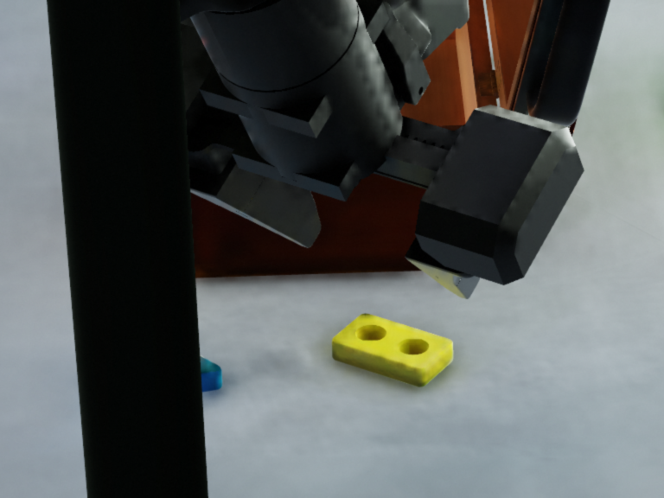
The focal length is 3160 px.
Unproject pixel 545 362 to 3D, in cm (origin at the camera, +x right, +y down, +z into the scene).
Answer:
(8.7, 4.7, 129.4)

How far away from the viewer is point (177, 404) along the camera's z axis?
1.825 feet

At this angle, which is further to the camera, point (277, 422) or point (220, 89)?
point (277, 422)

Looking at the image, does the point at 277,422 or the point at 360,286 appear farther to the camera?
the point at 360,286

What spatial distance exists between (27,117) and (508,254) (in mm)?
406

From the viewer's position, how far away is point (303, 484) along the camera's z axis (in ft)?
4.014

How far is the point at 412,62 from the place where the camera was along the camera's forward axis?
1.182 metres

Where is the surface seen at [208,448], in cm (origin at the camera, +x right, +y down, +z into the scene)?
(-4.9, 7.9, 124.7)

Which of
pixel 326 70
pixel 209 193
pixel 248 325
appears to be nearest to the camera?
pixel 326 70

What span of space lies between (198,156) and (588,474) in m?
0.195

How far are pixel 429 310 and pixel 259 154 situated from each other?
0.171 metres

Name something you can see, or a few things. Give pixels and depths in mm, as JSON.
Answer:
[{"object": "yellow block", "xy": [395, 347], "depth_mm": 1289}]

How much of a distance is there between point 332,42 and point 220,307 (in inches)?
9.35

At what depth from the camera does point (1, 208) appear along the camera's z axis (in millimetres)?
1418

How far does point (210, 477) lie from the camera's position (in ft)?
4.033

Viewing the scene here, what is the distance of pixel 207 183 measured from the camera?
48.55 inches

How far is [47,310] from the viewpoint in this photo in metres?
1.341

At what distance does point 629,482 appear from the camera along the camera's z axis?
121.8 cm
